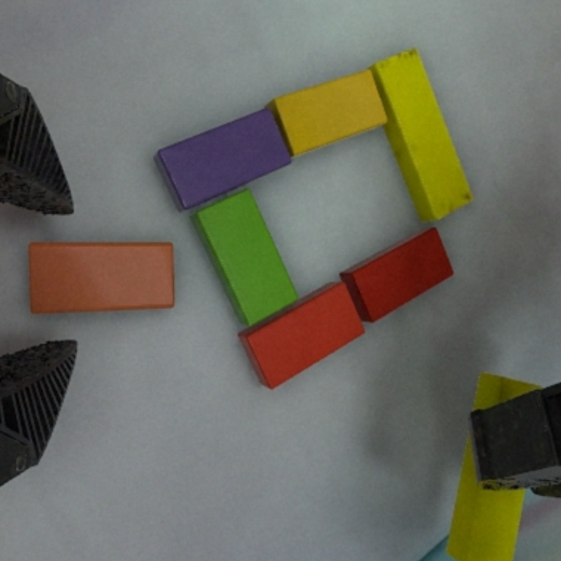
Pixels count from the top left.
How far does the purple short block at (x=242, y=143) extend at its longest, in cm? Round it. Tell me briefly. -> Around 6 cm long.
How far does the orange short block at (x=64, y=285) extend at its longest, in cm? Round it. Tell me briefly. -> Around 6 cm long.
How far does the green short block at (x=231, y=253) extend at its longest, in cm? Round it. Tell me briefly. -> Around 6 cm long.
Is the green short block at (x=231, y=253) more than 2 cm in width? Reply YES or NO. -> YES
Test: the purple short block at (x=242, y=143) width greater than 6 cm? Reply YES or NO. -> NO
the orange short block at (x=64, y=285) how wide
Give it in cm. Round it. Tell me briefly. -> 3 cm wide.
